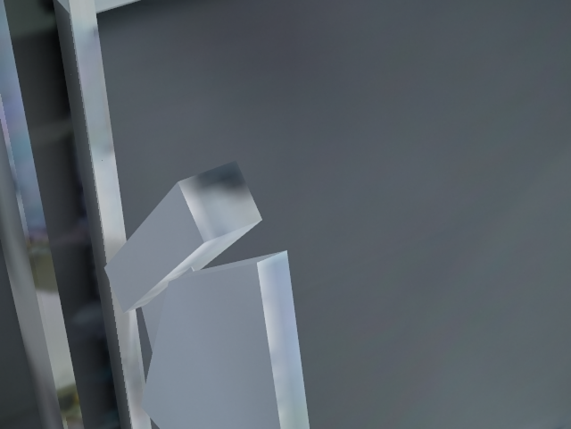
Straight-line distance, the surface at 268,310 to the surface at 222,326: 3.4 centimetres.
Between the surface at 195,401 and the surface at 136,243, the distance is 5.5 centimetres.
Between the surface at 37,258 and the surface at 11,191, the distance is 2.7 centimetres.
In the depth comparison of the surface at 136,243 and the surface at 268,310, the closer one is the surface at 268,310.
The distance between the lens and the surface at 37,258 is 40.0 centimetres.
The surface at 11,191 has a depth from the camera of 38.6 centimetres.
